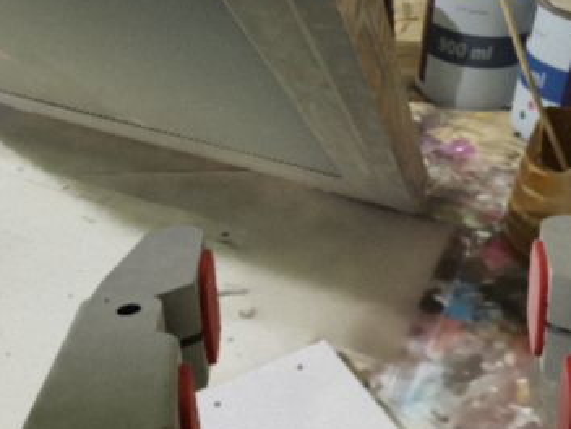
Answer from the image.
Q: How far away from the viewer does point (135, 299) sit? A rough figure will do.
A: 7 in
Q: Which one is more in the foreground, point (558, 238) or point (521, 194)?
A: point (558, 238)
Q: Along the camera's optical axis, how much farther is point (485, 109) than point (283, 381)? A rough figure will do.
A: 10 in
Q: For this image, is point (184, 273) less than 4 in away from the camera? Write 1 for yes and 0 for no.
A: 0
